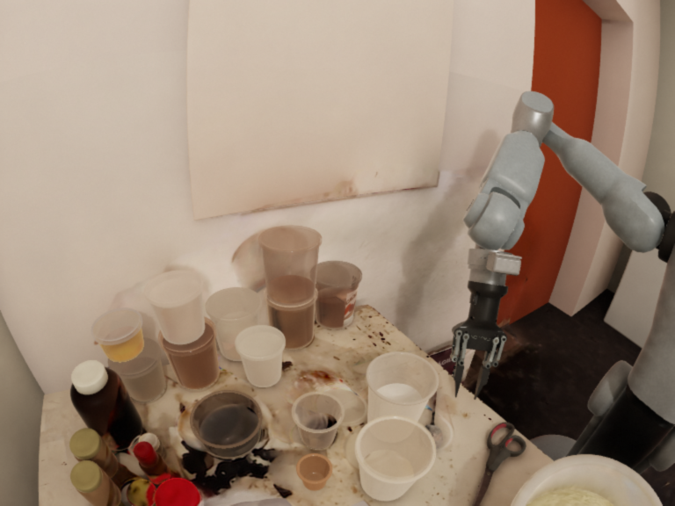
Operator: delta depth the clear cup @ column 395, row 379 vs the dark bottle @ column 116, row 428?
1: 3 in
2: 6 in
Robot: 2
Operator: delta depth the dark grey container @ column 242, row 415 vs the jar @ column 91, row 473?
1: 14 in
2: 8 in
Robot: 2
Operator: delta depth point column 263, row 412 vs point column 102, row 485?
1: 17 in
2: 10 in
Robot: 2
